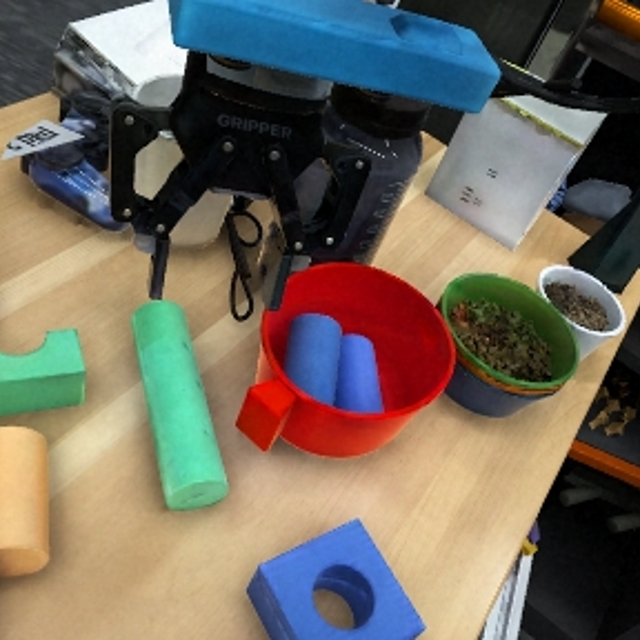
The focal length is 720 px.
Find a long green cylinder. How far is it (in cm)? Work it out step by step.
Location: (176, 394)
Opposite edges: (146, 410), (206, 398)
Size in the image = sqrt((206 - 146)**2 + (410 - 398)**2) = 61 px
True size ~ 4.0 cm
Distance from the camera = focal length * true size / size in the image = 720 * 4.0 / 61 = 47.2 cm
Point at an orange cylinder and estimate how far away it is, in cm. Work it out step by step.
Location: (12, 507)
Opposite edges: (8, 426), (8, 577)
Size in the image = 577 - 426 = 151 px
True size ~ 8.4 cm
Distance from the camera = focal length * true size / size in the image = 720 * 8.4 / 151 = 40.1 cm
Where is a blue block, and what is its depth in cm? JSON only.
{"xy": [372, 585], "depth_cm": 42.8}
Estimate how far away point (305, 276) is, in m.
0.534
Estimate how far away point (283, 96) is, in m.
0.342
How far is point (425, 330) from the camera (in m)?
0.556
